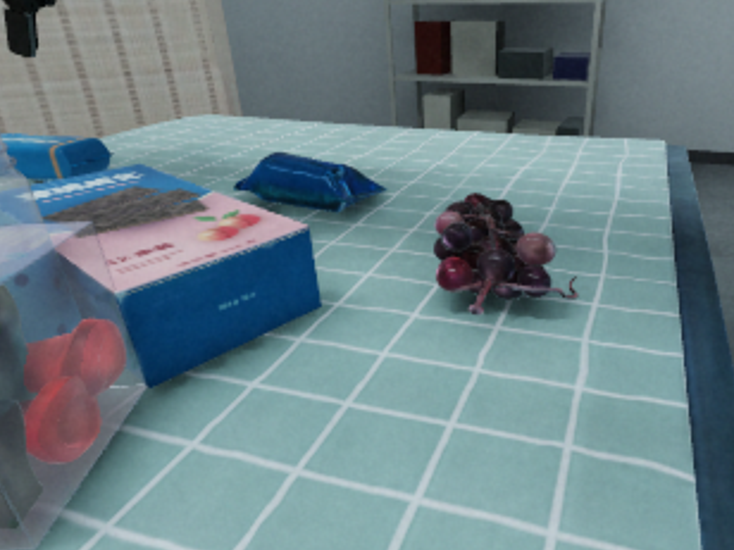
What's the z-distance of the point at (704,263) from the camera? Report lengths in mm. Digits only. Answer: 326
Tell me how far into the scene the blue snack packet at (289,182) sits, measured from the camera. Report lengths in mm. Digits only. Answer: 470
How far into the scene is the clear plastic box at (32,351), counting from the camera? Report lengths in mm. Digits only. Answer: 199
Find the depth of the point at (39,113). Report lengths in mm. Digits only. Answer: 1017
Is the point at (25,51) less than 700 mm out from the lens? Answer: yes
Find the distance between the point at (525,513) and the camera. Report lengths in mm. Digits only. Answer: 176
